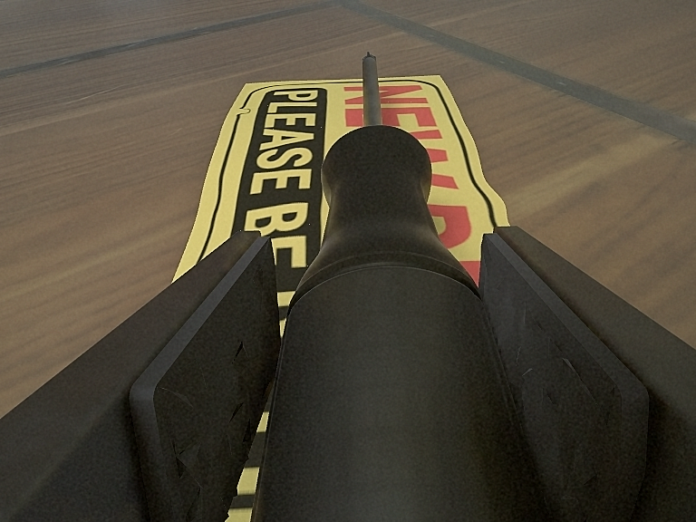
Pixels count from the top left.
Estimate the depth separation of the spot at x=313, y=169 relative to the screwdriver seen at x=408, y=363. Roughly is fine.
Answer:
11 cm
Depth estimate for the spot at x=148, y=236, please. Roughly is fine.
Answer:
15 cm
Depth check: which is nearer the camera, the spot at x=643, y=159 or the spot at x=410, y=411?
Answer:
The spot at x=410, y=411
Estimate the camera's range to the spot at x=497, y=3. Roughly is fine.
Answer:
33 cm
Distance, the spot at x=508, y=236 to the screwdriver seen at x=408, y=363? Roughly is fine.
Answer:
3 cm
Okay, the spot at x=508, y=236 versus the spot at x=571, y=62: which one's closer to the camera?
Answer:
The spot at x=508, y=236
